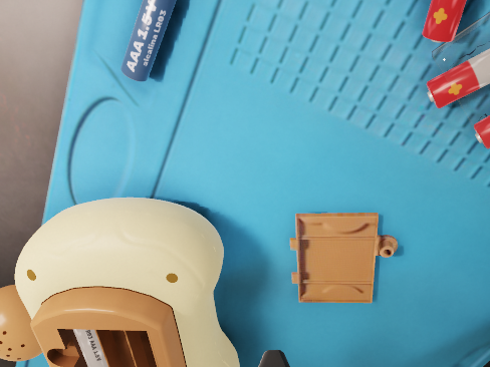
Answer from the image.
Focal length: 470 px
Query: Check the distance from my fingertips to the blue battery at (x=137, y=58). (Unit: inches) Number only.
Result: 4.5
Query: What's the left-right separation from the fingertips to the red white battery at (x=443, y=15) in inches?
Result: right 2.1
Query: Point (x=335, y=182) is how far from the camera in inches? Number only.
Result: 7.7
